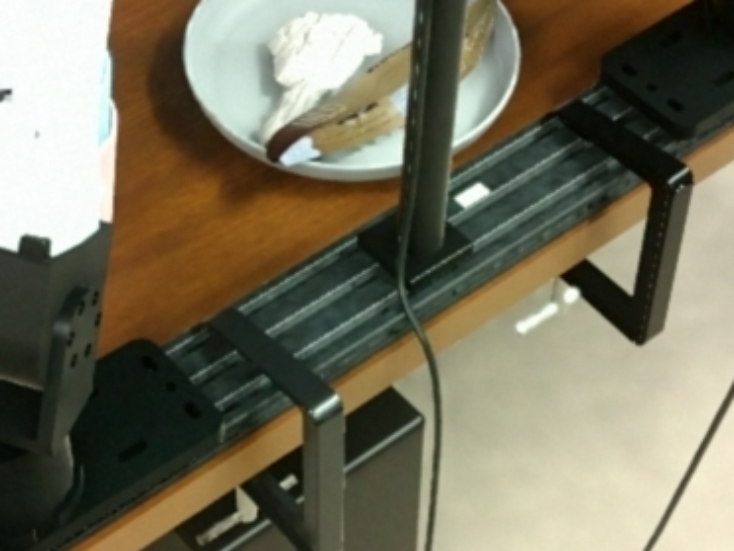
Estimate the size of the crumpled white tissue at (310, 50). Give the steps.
Actual span ≈ 6.1 cm
Opposite edges: (268, 49), (378, 54)
Apparent span = √((378 - 268)² + (54 - 49)²) = 110 px
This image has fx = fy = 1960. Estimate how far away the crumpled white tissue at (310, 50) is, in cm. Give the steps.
Distance from the camera = focal length · actual span / apparent span = 1960 · 6.1 / 110 = 108.7 cm
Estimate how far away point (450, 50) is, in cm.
86.5
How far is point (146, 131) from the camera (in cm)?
107.0
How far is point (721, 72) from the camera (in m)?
1.05
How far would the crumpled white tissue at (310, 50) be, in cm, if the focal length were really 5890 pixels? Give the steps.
Distance from the camera = focal length · actual span / apparent span = 5890 · 6.1 / 110 = 326.6 cm
